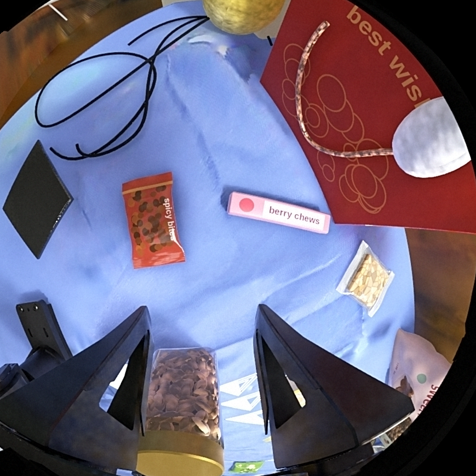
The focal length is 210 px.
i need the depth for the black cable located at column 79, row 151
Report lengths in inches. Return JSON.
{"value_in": 7}
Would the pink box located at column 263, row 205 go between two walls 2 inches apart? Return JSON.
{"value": true}
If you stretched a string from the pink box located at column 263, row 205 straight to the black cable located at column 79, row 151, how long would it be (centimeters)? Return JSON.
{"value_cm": 21}
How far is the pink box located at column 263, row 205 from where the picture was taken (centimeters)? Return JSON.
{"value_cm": 19}
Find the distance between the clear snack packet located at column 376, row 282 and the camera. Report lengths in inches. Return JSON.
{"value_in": 8}
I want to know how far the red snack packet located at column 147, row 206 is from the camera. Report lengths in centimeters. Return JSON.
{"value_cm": 19}
